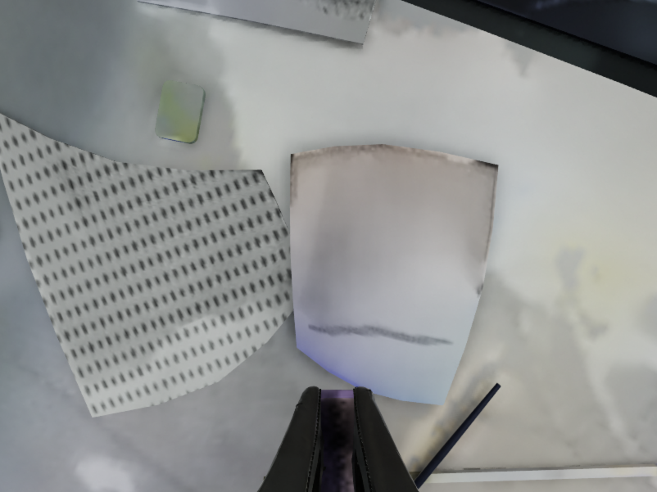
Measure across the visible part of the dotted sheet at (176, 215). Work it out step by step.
Real span ~ 13.5 cm
Opposite edges: (31, 270), (266, 181)
Span in pixels = sqrt((266 - 31)**2 + (270 - 181)**2) = 251 px
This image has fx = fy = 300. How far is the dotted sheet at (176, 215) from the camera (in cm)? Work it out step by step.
Distance = focal length * real span / span in pixels = 300 * 13.5 / 251 = 16.1 cm
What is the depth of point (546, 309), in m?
0.15
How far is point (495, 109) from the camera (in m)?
0.15
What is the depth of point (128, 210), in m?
0.16
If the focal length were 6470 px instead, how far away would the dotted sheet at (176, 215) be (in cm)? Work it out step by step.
Distance = focal length * real span / span in pixels = 6470 * 13.5 / 251 = 348.0 cm
